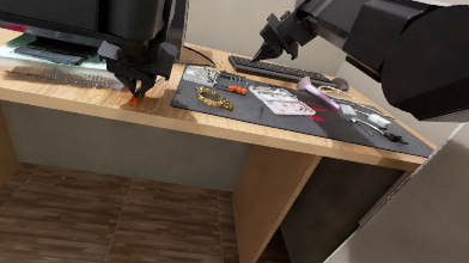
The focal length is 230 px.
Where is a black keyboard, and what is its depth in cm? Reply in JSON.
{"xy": [249, 67], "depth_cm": 72.9}
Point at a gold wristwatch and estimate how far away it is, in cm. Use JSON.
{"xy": [201, 90], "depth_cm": 46.2}
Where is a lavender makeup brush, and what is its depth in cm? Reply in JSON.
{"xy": [302, 85], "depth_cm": 67.3}
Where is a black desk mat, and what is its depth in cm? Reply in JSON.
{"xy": [342, 127], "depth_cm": 52.0}
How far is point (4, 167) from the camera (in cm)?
108.2
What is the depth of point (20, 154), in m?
1.196
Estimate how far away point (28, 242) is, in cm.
90.8
